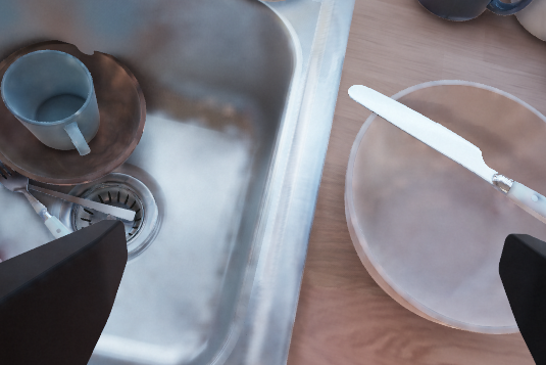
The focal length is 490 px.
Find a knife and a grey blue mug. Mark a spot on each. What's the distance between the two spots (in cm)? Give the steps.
Knife: at (383, 104), depth ≈ 36.7 cm
Grey blue mug: at (44, 97), depth ≈ 60.0 cm
Difference across the image ≈ 37.9 cm
Depth difference = 60.0 − 36.7 = 23.3 cm
Distance = √(difference across the image² + depth difference²) = √(37.9² + 23.3²) = 44.5 cm
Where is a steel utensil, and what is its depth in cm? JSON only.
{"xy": [121, 212], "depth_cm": 60.6}
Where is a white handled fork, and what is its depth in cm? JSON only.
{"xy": [11, 184], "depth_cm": 57.3}
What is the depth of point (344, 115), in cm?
46.2
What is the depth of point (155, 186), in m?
0.612
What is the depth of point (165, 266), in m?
0.575
